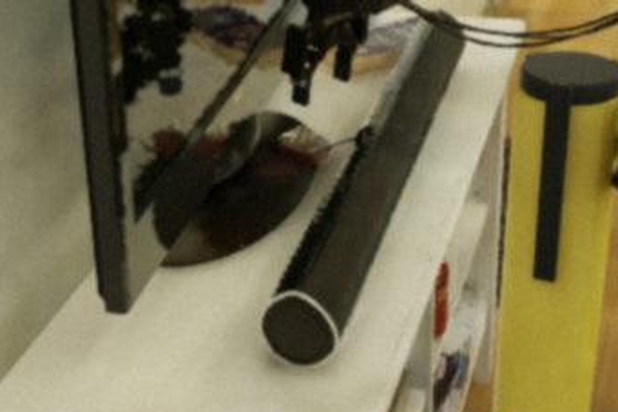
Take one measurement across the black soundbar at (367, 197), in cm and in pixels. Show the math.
Actual size ≈ 7.6 cm
Opposite edges: (333, 180), (394, 211)
Apparent size = √((394 - 333)² + (211 - 180)²) = 68 px
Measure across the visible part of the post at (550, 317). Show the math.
Actual size ≈ 6.3 cm
Opposite edges: (500, 313), (599, 321)
Apparent size = √((599 - 500)² + (321 - 313)²) = 99 px
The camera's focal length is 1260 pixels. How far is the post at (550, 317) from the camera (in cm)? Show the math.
Depth = focal length × actual size / apparent size = 1260 × 6.3 / 99 = 80.2 cm
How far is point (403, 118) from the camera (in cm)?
150.4
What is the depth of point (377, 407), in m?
1.138
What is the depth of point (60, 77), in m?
1.419
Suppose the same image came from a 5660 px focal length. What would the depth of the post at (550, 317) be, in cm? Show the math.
Depth = focal length × actual size / apparent size = 5660 × 6.3 / 99 = 360.2 cm
